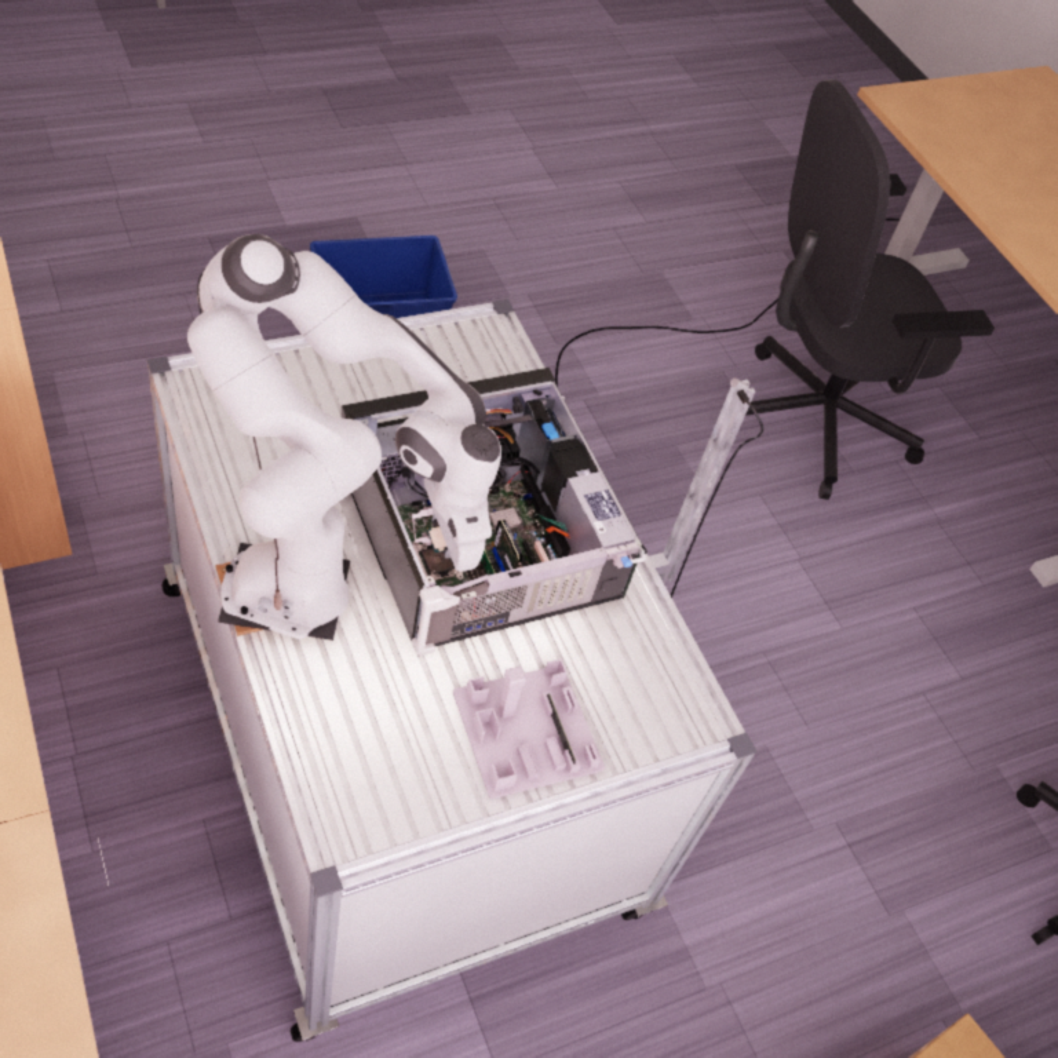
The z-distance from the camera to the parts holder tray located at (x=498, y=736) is 7ft.
